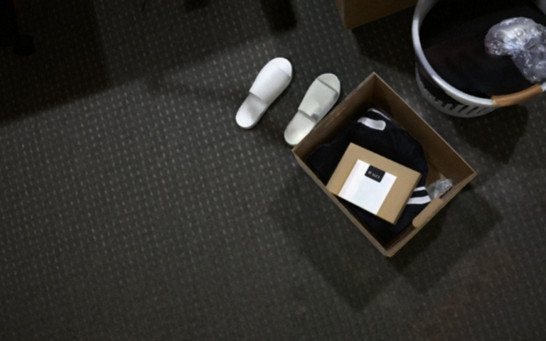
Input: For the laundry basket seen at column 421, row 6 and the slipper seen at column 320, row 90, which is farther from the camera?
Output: The slipper.
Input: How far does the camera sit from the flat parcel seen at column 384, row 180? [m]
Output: 1.50 meters.
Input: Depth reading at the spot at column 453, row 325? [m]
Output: 1.58 meters.
